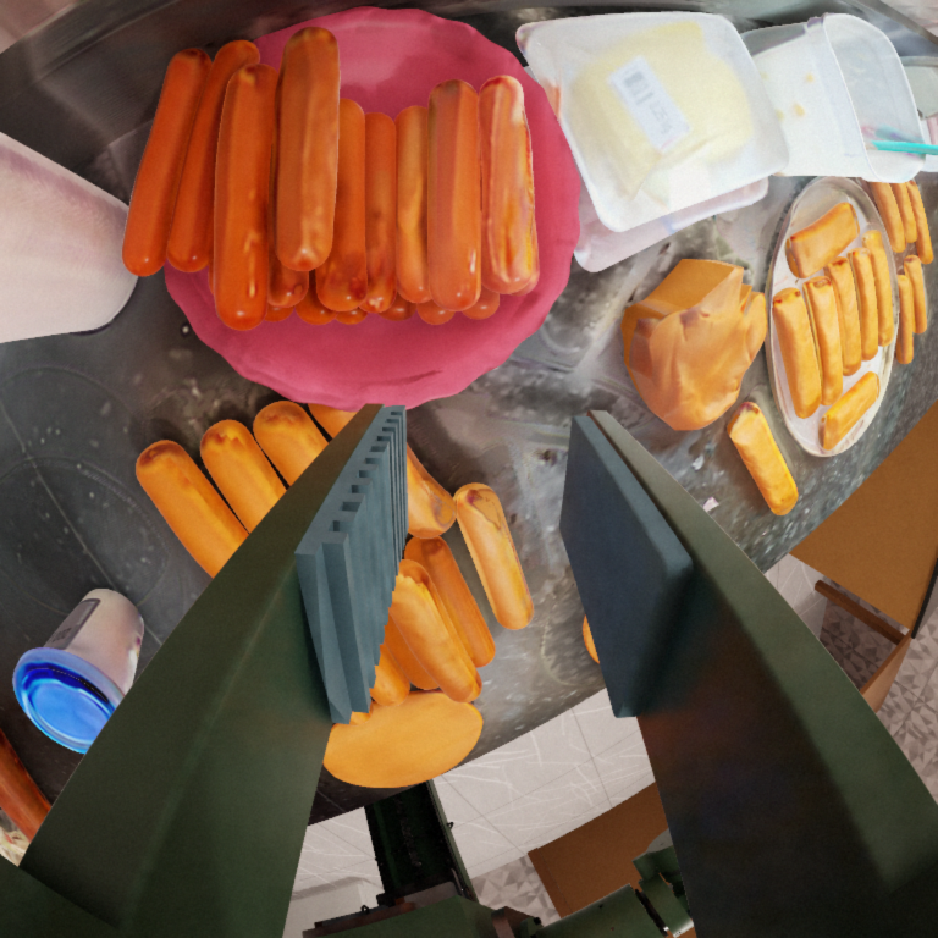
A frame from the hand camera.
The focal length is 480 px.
end effector to the white tray at (707, 130) axial (centimetres):
23.1
the point at (566, 261) alignment move from the gripper's centerline (centimetres; positive means left and up):
(-4.9, 4.2)
Wrist camera up/down from the tool axis toward the sausage at (448, 268):
up
closer to TCP (the point at (27, 330)/the long orange dough roll at (746, 429)):
point at (27, 330)
alignment offset from the gripper's centerline to the white tray at (707, 130) (centimetres; positive means left and up):
(-15.7, 14.9)
